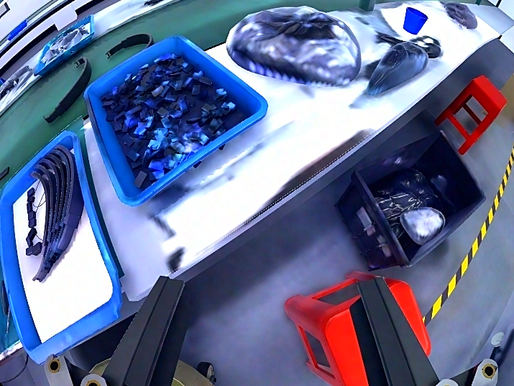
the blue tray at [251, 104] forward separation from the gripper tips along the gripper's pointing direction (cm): 29.1
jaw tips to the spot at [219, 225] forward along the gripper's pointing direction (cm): 17.4
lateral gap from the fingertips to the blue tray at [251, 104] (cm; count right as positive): -3.6
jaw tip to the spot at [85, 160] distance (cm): 43.2
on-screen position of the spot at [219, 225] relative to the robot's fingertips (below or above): above
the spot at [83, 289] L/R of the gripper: left
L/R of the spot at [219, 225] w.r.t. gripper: left
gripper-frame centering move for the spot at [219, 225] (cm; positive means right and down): [-7.3, 8.5]
